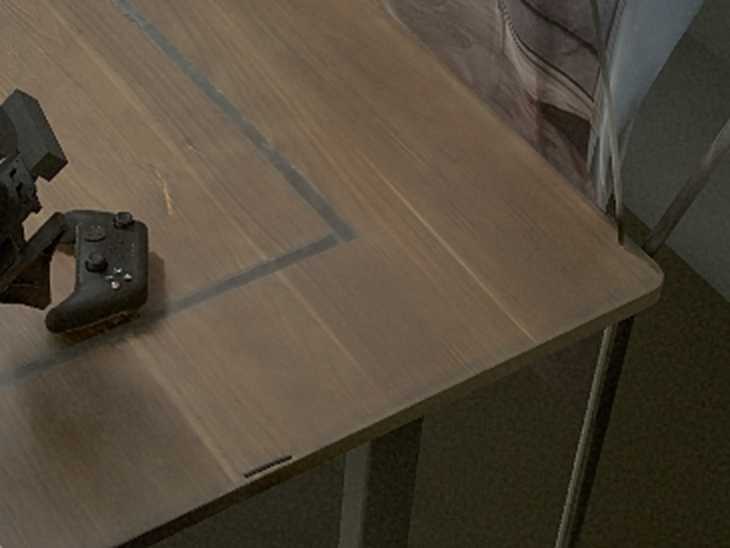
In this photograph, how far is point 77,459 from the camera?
1622mm

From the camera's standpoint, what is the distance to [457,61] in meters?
2.066

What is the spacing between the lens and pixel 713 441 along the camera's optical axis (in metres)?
2.834

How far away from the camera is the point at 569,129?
194.1 cm

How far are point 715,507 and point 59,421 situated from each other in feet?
4.536

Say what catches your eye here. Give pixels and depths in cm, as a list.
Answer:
- black controller (101, 233): 176.2 cm

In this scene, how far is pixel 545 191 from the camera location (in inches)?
75.69

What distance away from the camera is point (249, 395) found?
1690mm

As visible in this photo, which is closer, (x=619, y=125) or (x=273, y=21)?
(x=619, y=125)

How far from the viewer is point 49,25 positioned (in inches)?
81.83

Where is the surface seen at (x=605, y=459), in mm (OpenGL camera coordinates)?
(378, -291, -2794)

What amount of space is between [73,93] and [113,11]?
15.9 cm

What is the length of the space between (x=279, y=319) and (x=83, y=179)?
29.1 centimetres

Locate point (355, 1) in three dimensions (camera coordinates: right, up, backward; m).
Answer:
(-0.012, 0.330, -2.147)

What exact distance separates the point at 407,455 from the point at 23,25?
70.5 centimetres

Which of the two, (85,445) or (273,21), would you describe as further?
(273,21)

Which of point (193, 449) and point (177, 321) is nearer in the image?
point (193, 449)

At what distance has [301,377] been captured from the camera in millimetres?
1710
